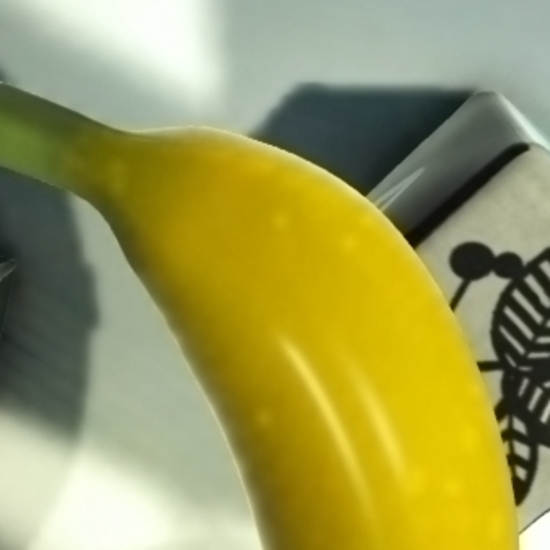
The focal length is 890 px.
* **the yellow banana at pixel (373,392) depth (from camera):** 114 mm
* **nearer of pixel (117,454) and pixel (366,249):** pixel (366,249)
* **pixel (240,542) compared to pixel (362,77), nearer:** pixel (362,77)
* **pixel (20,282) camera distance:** 290 mm
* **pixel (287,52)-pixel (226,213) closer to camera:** pixel (226,213)
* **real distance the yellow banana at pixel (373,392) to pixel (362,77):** 164 mm
